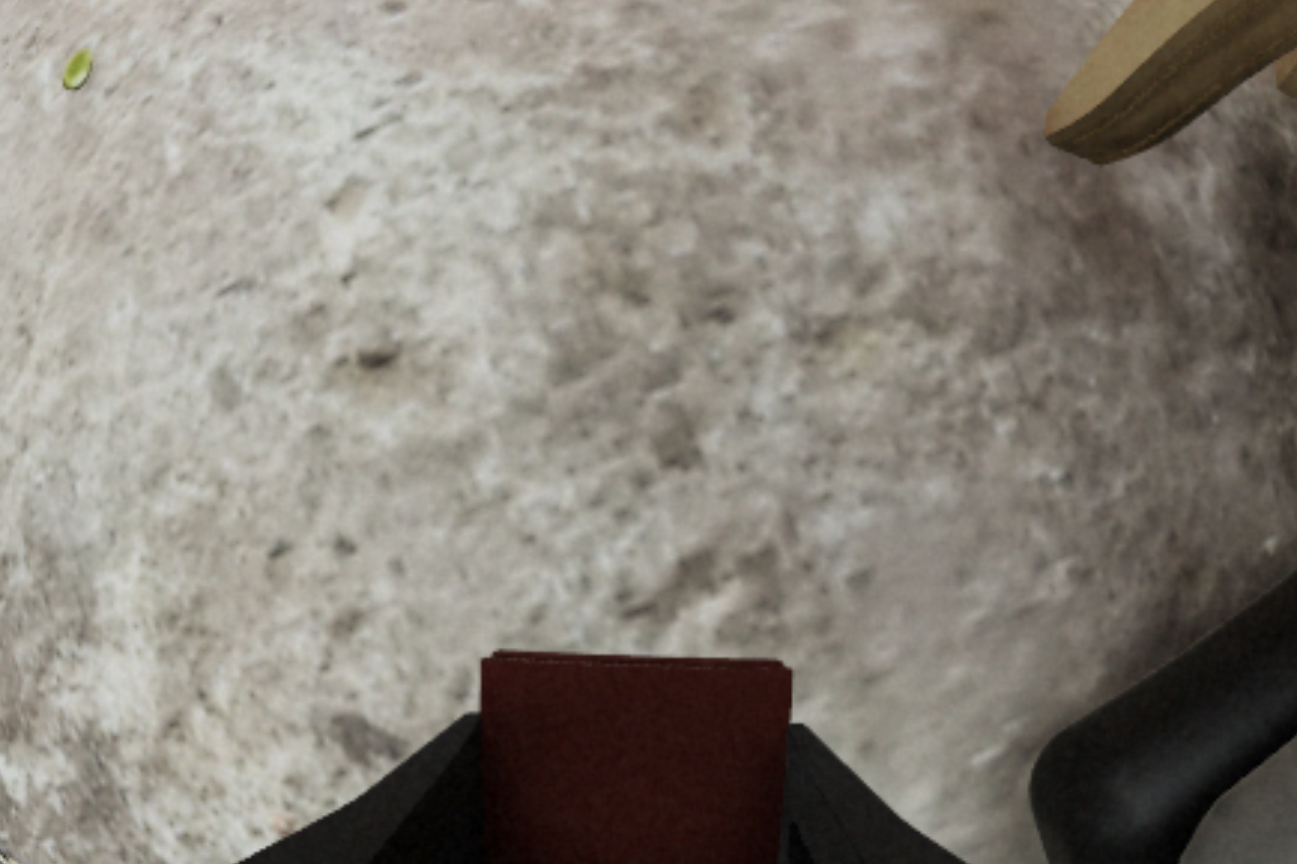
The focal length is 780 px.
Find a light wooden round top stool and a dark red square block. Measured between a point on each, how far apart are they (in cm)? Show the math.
Light wooden round top stool: pixel (1220, 1), depth ≈ 15.3 cm
Dark red square block: pixel (581, 727), depth ≈ 10.6 cm
Difference in the image plane ≈ 25.7 cm
Depth difference = 15.3 - 10.6 = 4.7 cm
Straight-line distance = √(difference in the image plane² + depth difference²) = √(25.7² + 4.7²) = 26.1 cm
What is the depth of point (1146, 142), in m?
0.238
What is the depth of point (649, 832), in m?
0.106
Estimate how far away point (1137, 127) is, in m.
0.232
